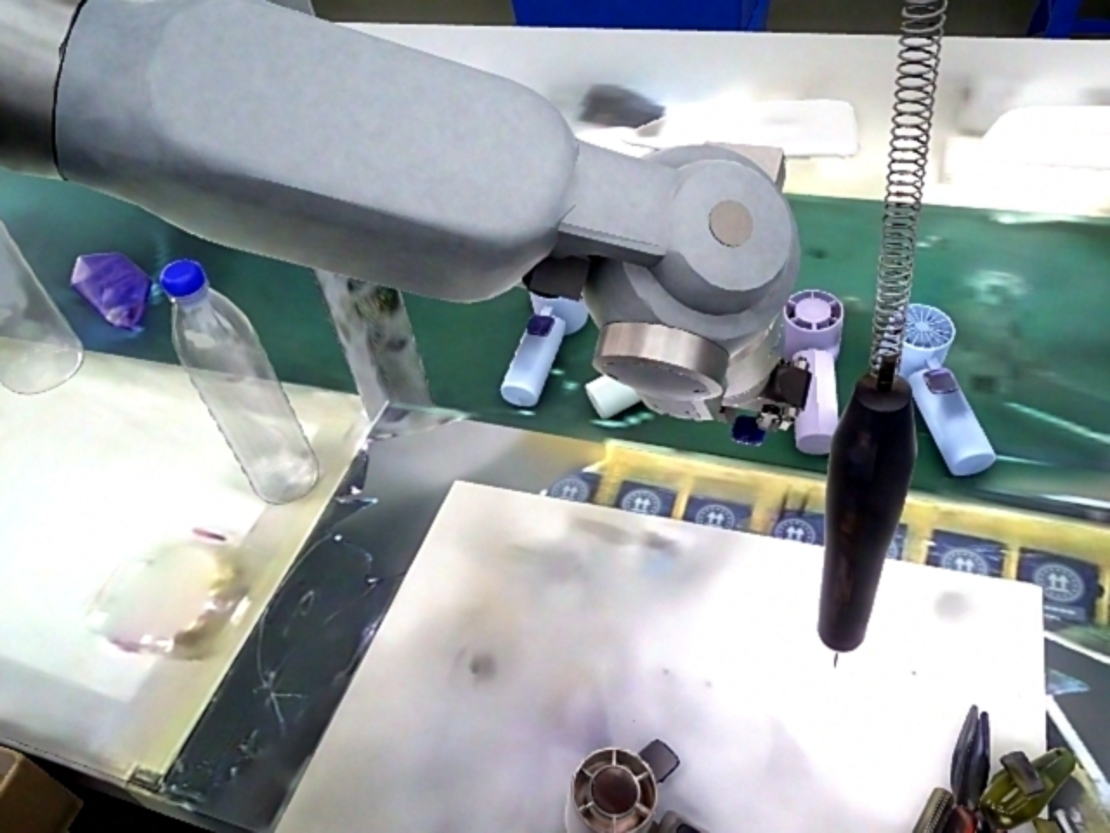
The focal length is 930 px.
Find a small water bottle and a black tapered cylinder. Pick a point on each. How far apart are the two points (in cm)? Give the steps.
Small water bottle: pixel (214, 356), depth ≈ 68.3 cm
Black tapered cylinder: pixel (871, 432), depth ≈ 38.0 cm
Offset in the image plane ≈ 38.4 cm
Depth offset = 68.3 − 38.0 = 30.3 cm
Distance = √(offset in the image plane² + depth offset²) = √(38.4² + 30.3²) = 48.9 cm
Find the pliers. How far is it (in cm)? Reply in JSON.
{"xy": [973, 769], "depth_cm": 57.4}
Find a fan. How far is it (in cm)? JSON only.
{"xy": [535, 353], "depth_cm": 86.2}
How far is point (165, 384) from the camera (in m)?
0.95
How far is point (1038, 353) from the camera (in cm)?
83.1
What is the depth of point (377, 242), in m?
0.35
